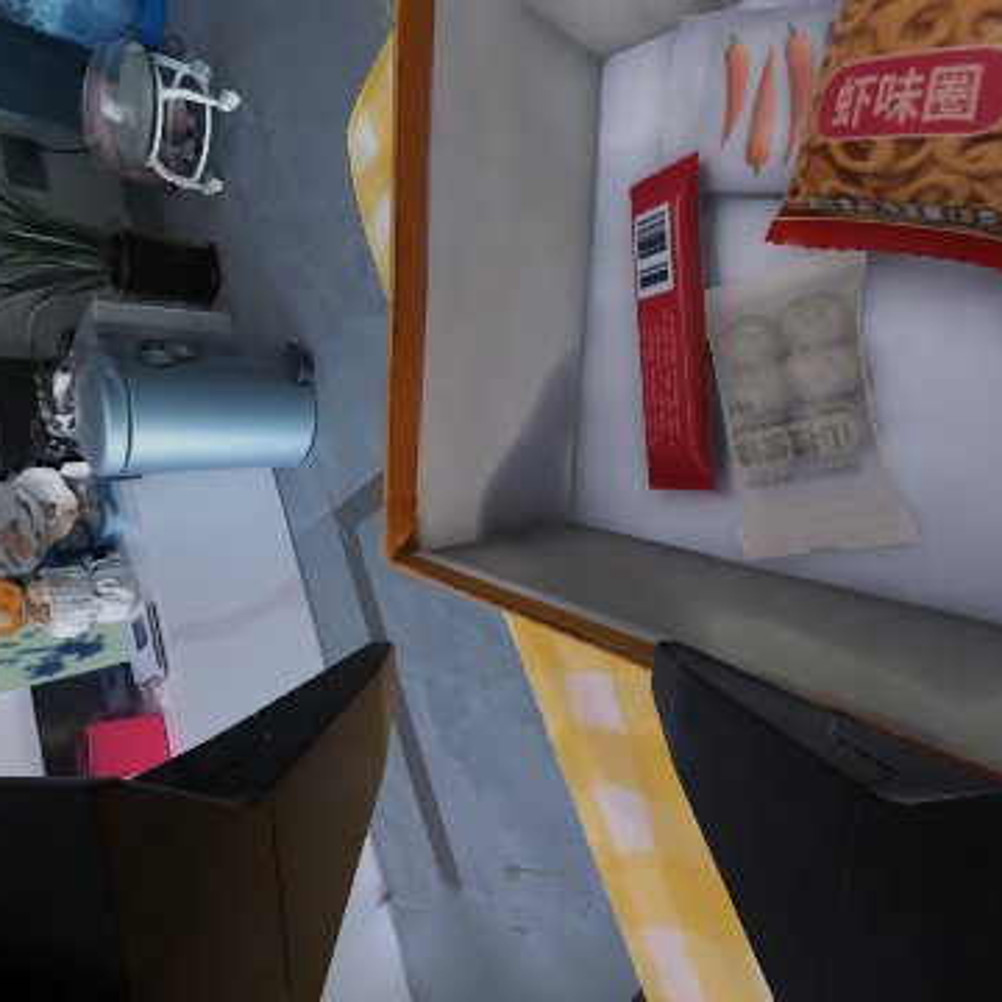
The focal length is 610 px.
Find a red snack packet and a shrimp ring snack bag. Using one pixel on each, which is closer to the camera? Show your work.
Red snack packet: pixel (672, 285), depth ≈ 22.3 cm
Shrimp ring snack bag: pixel (911, 160), depth ≈ 14.3 cm
Compare the depths: 14.3 < 22.3
Closer to the camera: shrimp ring snack bag
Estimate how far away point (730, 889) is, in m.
0.081
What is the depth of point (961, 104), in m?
0.132
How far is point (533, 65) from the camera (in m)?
0.229
